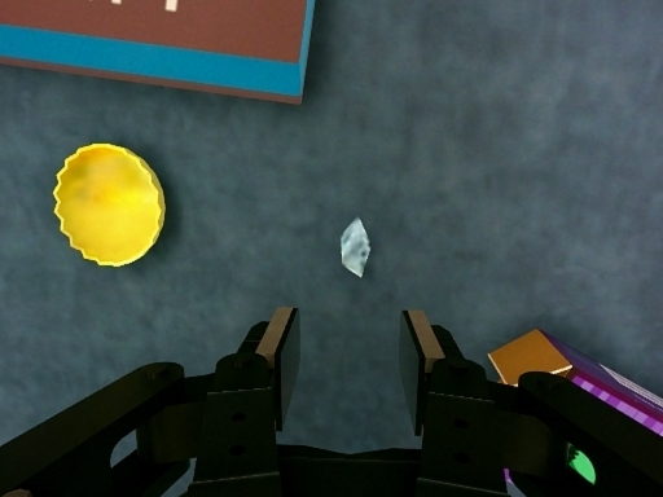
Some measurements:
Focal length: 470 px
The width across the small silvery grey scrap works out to 1.3 cm.
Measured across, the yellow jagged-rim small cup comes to 4.6 cm.
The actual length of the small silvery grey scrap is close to 2.6 cm.
